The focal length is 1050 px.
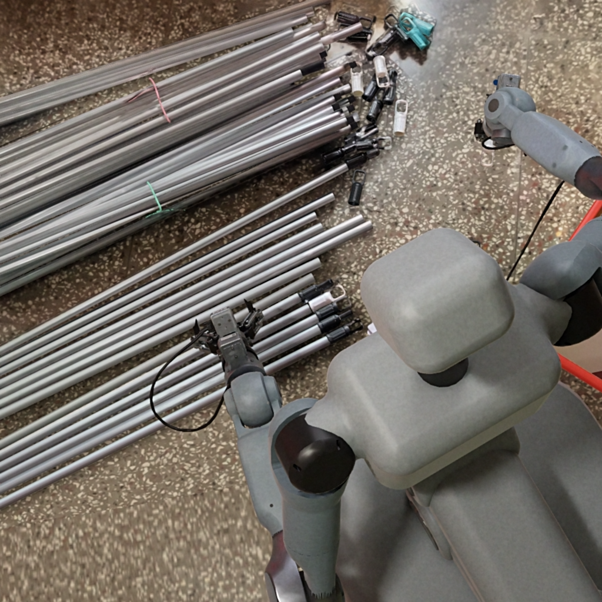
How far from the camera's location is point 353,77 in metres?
2.434

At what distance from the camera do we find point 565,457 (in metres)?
1.904

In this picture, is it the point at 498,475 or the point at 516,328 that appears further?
the point at 498,475

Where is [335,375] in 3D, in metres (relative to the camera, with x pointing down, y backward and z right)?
(0.104, -1.454, 0.049)

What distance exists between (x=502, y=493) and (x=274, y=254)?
86.8 centimetres

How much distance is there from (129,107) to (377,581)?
1.248 meters

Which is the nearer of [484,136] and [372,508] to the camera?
[372,508]

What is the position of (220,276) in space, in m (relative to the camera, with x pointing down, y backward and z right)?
(-0.056, -2.335, -0.180)

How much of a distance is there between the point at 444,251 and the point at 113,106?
1.416 m

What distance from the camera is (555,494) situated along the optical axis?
1886mm

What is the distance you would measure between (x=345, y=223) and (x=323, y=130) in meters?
0.217

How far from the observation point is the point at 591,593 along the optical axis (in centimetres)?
166.7

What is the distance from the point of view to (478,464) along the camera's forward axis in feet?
5.580

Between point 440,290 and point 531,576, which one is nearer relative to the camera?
point 440,290

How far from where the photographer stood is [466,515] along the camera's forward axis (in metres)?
1.687

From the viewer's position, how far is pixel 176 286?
234.1cm

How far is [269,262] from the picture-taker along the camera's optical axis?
2.334 metres
